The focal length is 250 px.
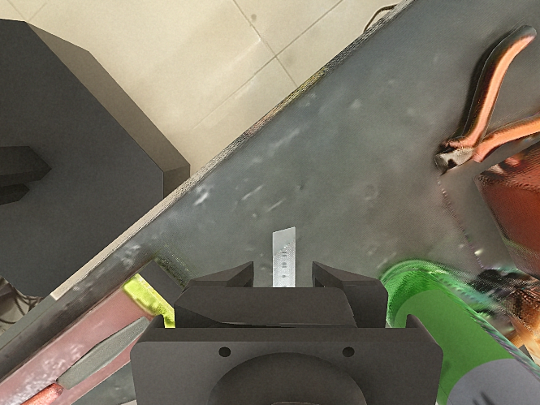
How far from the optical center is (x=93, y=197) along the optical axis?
2.349ft

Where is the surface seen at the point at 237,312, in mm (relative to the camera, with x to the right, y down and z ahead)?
(-12, 42, 98)

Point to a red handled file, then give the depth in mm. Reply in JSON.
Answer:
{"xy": [101, 357], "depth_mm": 203}

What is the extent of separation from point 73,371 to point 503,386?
11.11 inches

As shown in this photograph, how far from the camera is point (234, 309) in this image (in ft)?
0.324

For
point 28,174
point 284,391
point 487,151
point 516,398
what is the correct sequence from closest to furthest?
1. point 284,391
2. point 516,398
3. point 487,151
4. point 28,174

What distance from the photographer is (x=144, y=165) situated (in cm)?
68.7

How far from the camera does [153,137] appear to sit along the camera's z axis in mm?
785

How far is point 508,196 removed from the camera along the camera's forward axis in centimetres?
15.9

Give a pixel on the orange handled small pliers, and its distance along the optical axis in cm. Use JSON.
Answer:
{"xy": [471, 134], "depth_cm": 16.1}

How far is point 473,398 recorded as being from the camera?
0.377 feet

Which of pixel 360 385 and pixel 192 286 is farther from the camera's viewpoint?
pixel 192 286

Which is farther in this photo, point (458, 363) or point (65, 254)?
point (65, 254)

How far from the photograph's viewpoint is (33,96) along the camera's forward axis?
0.653m

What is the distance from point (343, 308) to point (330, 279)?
3.5 cm

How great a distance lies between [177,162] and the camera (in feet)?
2.649

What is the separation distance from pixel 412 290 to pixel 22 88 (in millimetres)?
950

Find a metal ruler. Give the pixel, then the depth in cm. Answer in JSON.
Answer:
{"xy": [282, 277], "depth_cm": 21.1}

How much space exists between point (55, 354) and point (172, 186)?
590 mm

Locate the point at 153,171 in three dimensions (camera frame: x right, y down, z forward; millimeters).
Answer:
(-318, -87, 690)
